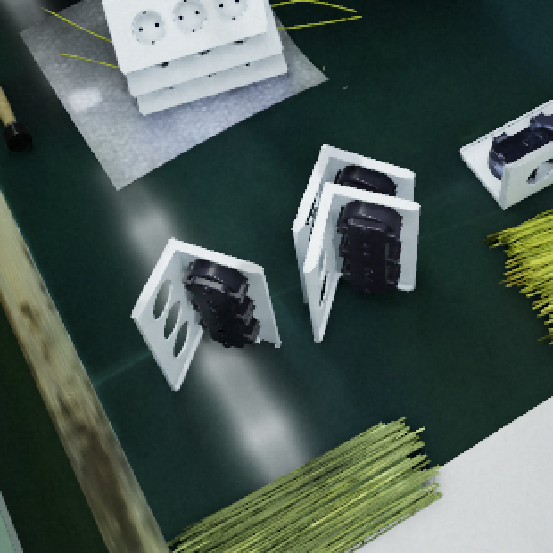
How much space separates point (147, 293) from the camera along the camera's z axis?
81.6 centimetres

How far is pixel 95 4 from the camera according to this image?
122.6cm

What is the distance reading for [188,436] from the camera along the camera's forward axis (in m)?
0.953

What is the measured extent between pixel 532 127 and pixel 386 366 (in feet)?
1.018

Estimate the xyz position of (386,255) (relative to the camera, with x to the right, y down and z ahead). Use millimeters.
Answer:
(102, -20, 900)

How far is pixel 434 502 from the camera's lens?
90.3cm

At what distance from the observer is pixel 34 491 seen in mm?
940

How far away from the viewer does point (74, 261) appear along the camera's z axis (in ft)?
3.461

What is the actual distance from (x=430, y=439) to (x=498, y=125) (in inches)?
14.64

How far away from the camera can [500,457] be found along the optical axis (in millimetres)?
916

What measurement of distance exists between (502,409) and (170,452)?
0.323m

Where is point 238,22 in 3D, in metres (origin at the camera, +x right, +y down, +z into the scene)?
(-0.043, -0.287, 1.049)

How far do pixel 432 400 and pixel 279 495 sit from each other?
0.176 meters

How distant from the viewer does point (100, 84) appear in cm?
116.3

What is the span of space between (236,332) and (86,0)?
0.566 metres

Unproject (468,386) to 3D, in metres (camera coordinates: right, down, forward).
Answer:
(0.184, 0.105, 0.951)

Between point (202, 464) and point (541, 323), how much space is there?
363 millimetres

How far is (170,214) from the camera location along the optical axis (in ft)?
3.511
